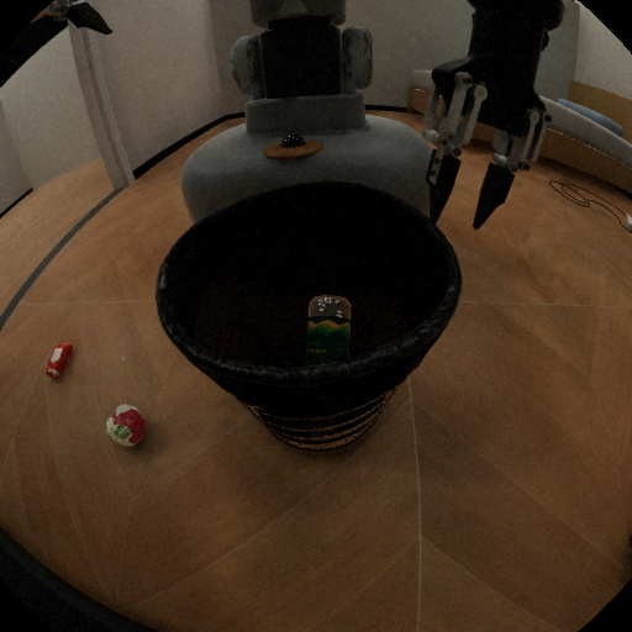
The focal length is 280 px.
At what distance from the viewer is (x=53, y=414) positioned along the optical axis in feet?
1.218

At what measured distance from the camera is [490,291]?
1.728ft

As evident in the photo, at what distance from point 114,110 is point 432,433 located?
1839 millimetres

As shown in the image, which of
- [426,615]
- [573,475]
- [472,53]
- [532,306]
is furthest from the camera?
[532,306]

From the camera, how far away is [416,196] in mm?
420

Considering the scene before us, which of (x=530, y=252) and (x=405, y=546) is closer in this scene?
(x=405, y=546)

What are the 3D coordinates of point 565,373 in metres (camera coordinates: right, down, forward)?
(0.473, 0.109, 0.380)

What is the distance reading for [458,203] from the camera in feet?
2.627

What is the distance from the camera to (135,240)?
2.503ft

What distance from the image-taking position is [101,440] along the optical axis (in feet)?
1.147

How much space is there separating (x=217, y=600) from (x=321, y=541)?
16.3 centimetres

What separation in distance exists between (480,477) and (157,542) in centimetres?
45.3

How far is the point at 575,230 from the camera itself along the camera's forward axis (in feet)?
2.385

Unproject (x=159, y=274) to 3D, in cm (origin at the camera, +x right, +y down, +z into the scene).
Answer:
(-11.9, -3.2, 19.2)

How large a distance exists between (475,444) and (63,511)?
66.9 centimetres

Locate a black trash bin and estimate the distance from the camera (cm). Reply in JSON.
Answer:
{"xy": [401, 273], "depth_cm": 28.4}

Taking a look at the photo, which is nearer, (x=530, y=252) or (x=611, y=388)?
(x=611, y=388)

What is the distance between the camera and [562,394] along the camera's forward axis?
355mm
